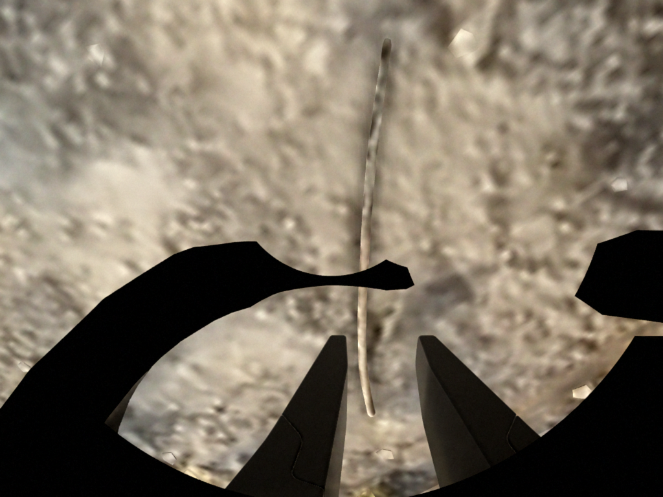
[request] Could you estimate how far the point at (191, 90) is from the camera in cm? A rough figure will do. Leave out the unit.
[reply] 14
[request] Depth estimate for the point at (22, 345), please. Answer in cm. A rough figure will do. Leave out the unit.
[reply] 19
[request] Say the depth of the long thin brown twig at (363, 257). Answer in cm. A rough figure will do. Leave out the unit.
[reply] 17
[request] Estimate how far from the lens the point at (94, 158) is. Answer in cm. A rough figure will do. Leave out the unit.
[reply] 15
